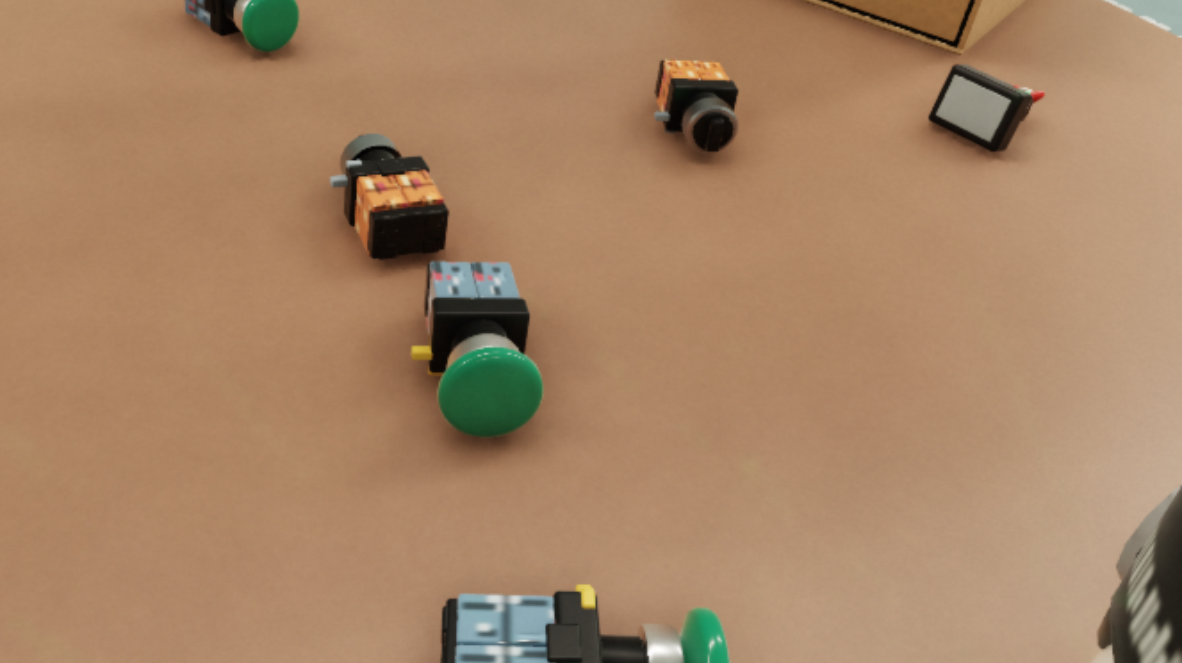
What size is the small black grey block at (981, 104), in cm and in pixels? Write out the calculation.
Real size ≈ 5.1 cm
Edges: (943, 85), (1019, 123)
Size in the image = √((1019 - 943)² + (123 - 85)²) = 85 px
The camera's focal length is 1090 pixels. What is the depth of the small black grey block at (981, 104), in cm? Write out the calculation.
Distance = focal length · real size / size in the image = 1090 · 5.1 / 85 = 65.4 cm
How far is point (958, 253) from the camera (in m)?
0.57
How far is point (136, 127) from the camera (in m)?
0.58
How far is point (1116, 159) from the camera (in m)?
0.69
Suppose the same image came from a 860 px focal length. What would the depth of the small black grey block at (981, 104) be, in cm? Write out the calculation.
Distance = focal length · real size / size in the image = 860 · 5.1 / 85 = 51.6 cm
